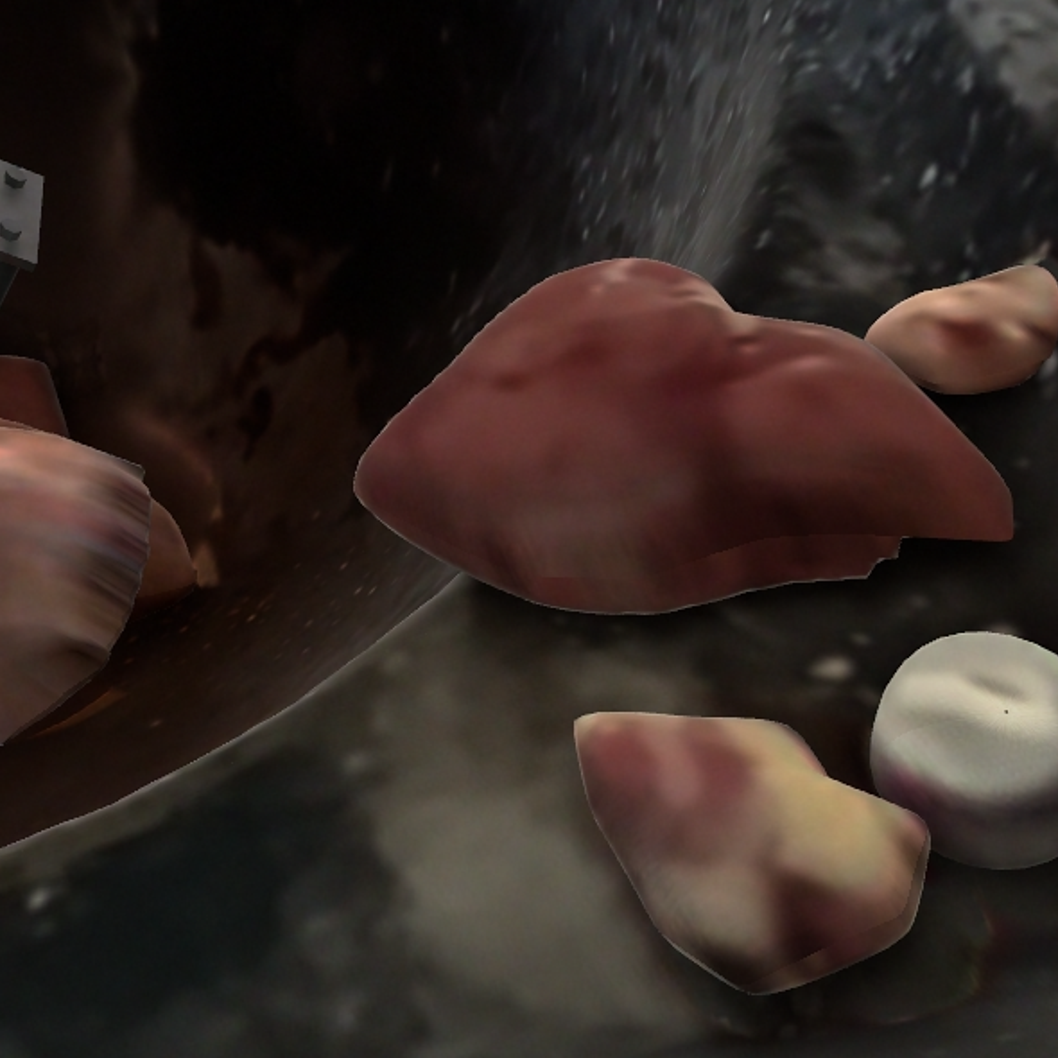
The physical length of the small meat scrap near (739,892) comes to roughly 4.5 centimetres.
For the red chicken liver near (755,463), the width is 8.0 centimetres.
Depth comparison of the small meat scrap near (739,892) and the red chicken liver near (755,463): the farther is the red chicken liver.
